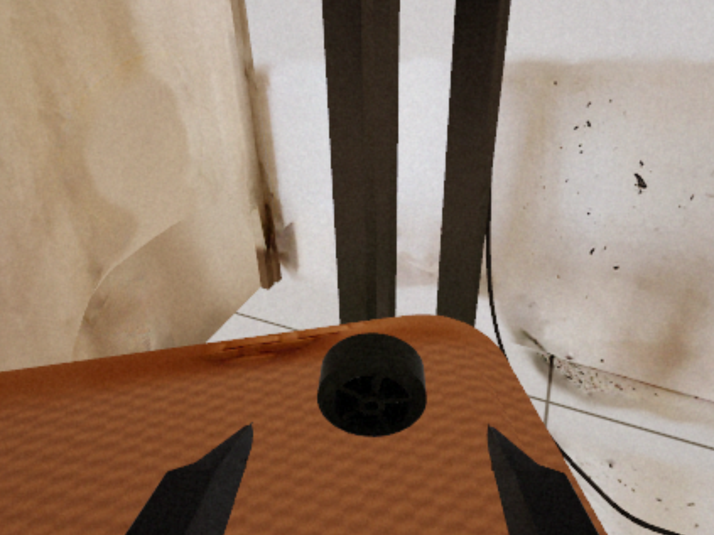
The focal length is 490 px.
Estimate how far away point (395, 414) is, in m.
0.19
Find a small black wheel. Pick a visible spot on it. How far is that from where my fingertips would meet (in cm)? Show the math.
Where the fingertips would meet: at (368, 425), depth: about 15.9 cm
Small black wheel: at (375, 405), depth: about 18.3 cm
Forward = object depth - fingertip depth = 18.3 - 15.9 = 2.4 cm
Right of the fingertips: about 0.2 cm
Down from the fingertips: about 0.4 cm
Distance = sqrt(forward^2 + right^2 + down^2) = sqrt(2.4^2 + 0.2^2 + 0.4^2) = 2.4 cm
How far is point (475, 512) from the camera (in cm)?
16.7
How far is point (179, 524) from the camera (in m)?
0.10
